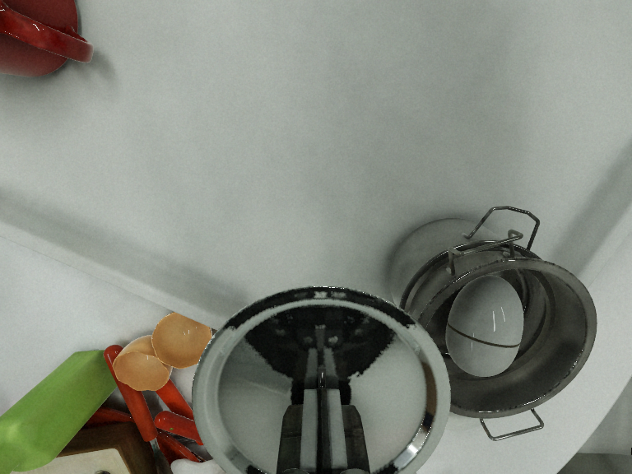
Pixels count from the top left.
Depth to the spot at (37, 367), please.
34 cm

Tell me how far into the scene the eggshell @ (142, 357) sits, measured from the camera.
32 cm

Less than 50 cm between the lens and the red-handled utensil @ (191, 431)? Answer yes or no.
Yes

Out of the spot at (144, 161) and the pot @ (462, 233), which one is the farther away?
The spot at (144, 161)

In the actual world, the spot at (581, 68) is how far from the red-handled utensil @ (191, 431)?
40 cm

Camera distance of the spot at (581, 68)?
24 cm

